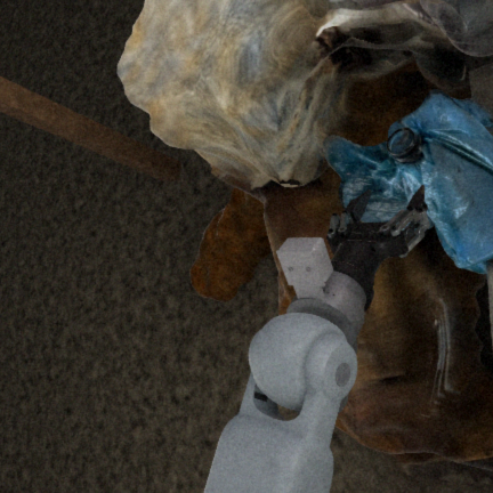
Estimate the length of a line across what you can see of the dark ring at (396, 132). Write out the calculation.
Physical span ≈ 4.7 cm
Edge pixels: (390, 155), (415, 130)
Apparent span = sqrt((415 - 390)^2 + (155 - 130)^2) = 35 px
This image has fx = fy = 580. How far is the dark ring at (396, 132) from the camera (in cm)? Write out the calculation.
Depth = focal length * physical span / apparent span = 580 * 4.7 / 35 = 77.9 cm
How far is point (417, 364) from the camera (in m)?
1.040
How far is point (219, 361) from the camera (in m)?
1.776
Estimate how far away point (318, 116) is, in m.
1.001
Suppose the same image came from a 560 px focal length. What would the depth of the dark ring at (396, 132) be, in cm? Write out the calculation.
Depth = focal length * physical span / apparent span = 560 * 4.7 / 35 = 75.2 cm
